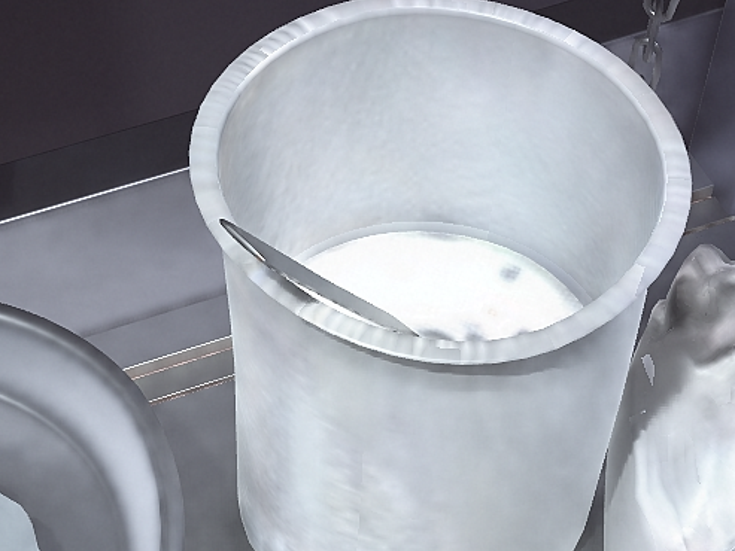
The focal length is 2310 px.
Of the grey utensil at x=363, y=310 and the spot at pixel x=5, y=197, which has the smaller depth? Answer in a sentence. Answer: It's the grey utensil at x=363, y=310.
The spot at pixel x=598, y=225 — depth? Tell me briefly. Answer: Around 886 millimeters.
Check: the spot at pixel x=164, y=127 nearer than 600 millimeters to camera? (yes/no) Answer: No
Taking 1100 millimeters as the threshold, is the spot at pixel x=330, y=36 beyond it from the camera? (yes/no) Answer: No
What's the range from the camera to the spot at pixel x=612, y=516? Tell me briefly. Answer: Estimated at 929 millimeters.
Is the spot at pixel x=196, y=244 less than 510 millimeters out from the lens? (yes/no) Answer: No
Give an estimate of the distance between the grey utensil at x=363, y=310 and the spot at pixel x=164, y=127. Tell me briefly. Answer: Looks like 188 millimeters.
